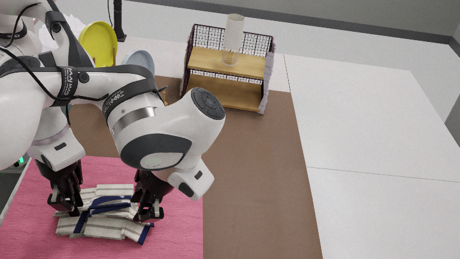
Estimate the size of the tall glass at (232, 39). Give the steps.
Real size ≈ 18.8 cm
Endpoints: (229, 65), (236, 13)
Size in pixels = √((236 − 229)² + (65 − 13)²) = 52 px
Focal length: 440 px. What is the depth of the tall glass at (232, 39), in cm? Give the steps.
Distance = focal length × real size / size in pixels = 440 × 18.8 / 52 = 159.1 cm
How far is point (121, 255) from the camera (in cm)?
96.5
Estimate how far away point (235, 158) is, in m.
1.430
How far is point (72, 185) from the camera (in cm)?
94.4
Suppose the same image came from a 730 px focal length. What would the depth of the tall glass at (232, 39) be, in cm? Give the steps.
Distance = focal length × real size / size in pixels = 730 × 18.8 / 52 = 263.9 cm
